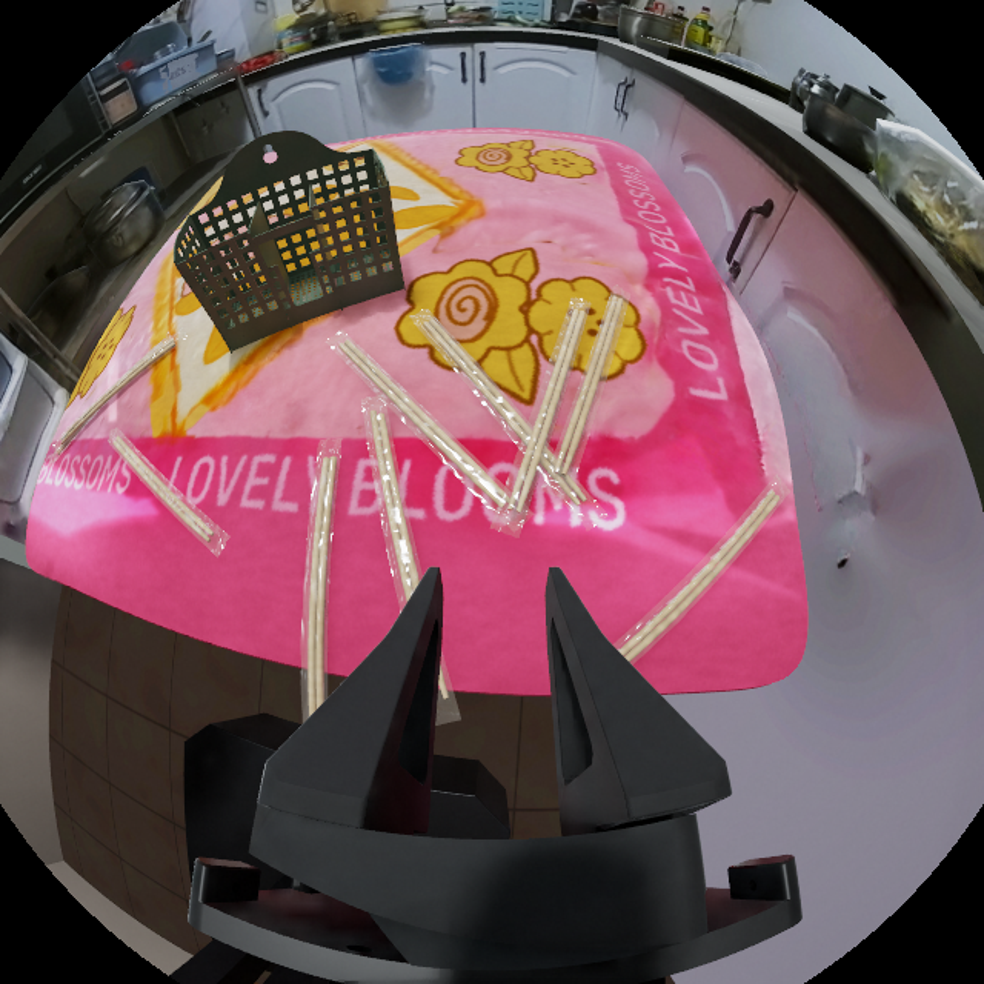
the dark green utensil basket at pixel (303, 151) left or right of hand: Left.
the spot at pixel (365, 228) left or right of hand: Left.
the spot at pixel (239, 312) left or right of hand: Left.
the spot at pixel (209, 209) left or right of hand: Left.
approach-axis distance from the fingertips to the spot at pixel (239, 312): 10 inches.
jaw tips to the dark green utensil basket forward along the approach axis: 11 inches.
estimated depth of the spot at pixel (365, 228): 13 inches.
